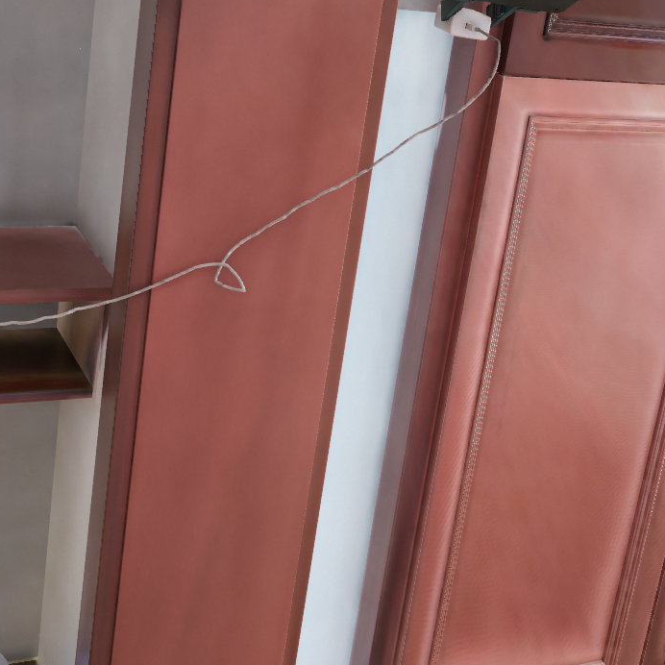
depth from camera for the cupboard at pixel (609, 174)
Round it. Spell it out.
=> One hundred seventy-eight centimetres
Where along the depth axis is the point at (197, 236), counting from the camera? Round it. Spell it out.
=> One hundred fifty-seven centimetres
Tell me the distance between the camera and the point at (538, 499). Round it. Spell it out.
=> One hundred ninety-six centimetres
